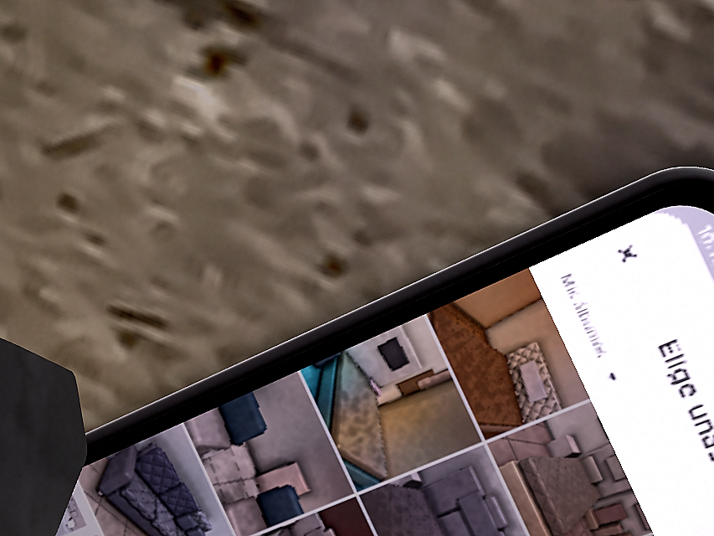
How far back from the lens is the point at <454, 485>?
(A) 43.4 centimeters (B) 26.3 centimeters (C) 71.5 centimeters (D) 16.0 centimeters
(D) 16.0 centimeters

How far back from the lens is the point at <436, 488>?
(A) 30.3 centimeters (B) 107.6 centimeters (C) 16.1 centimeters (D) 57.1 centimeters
(C) 16.1 centimeters

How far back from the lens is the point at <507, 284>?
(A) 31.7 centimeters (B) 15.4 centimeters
(B) 15.4 centimeters

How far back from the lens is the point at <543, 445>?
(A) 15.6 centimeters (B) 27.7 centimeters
(A) 15.6 centimeters

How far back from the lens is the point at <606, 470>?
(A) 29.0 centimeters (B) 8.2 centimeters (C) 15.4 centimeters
(C) 15.4 centimeters

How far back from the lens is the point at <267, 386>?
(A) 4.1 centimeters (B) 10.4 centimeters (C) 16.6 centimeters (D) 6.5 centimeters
(C) 16.6 centimeters

